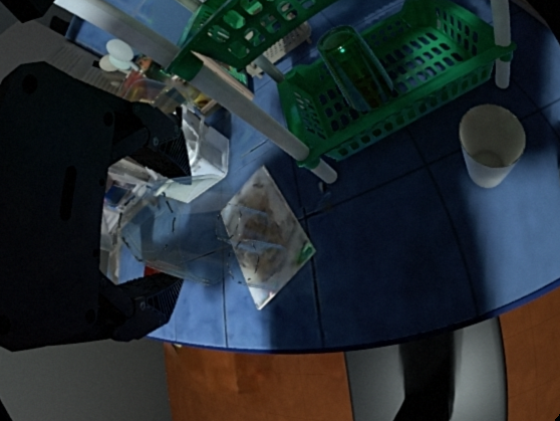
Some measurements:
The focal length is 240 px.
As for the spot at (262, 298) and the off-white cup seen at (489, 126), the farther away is the spot at (262, 298).
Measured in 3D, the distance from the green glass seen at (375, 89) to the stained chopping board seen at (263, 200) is 10.5 in.
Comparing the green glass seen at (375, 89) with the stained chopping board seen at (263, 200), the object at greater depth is the stained chopping board.
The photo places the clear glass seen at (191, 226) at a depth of 8.0 in.
